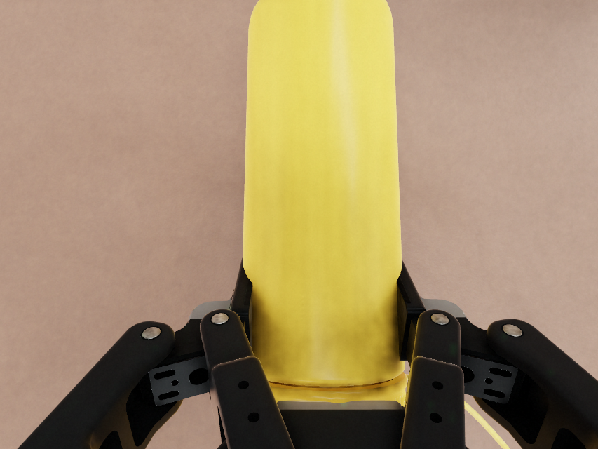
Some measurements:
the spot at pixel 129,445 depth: 10.0 cm
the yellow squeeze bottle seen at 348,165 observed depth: 13.3 cm
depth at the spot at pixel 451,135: 23.5 cm
